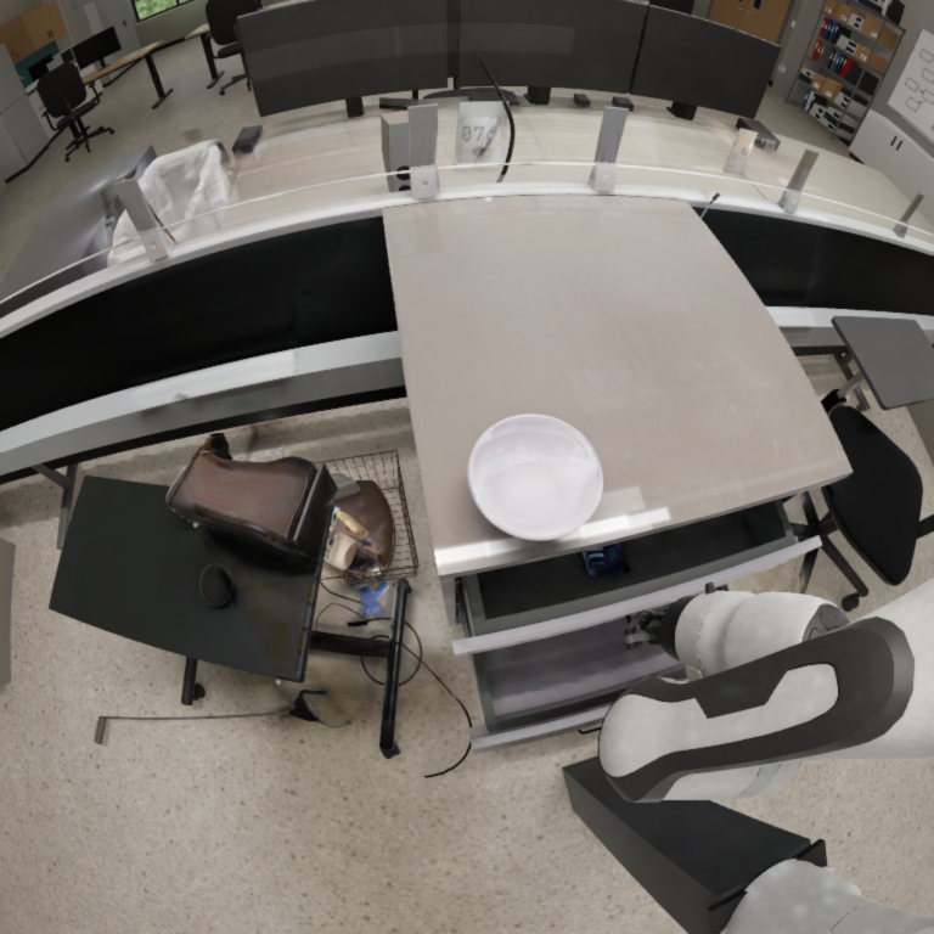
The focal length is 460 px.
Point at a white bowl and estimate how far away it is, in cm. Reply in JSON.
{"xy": [540, 482], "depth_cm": 49.2}
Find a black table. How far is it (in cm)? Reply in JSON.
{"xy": [133, 528], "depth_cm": 71.8}
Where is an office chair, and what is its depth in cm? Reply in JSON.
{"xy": [885, 483], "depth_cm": 94.6}
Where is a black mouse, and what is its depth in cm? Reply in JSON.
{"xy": [214, 579], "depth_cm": 65.0}
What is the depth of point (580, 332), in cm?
59.6
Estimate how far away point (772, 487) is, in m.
0.51
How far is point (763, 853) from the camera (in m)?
0.34
